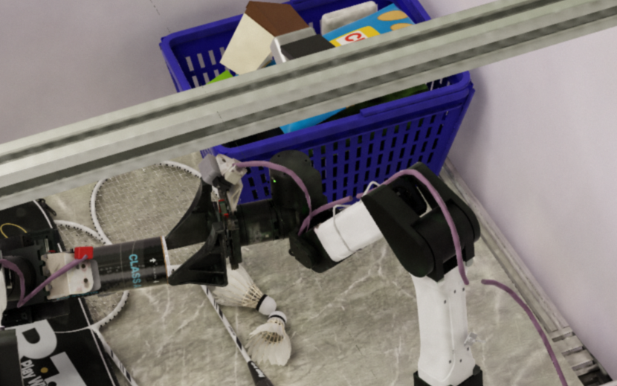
quick check: the spot at pixel 305,32 or the spot at pixel 386,112 closer to cam? -> the spot at pixel 305,32
Say the depth of the spot at pixel 382,251. No need to be exact. Don't use digits. -> three hundred eight centimetres
Estimate how far from the lens the spot at pixel 441,382 is. No need to be exact. Don't use digits. -> two hundred sixty-four centimetres
camera to the spot at pixel 166,58 longer than camera to the spot at pixel 456,245? -> yes
Would the spot at pixel 230,91 be more than 300 centimetres from the camera in this shot? -> no
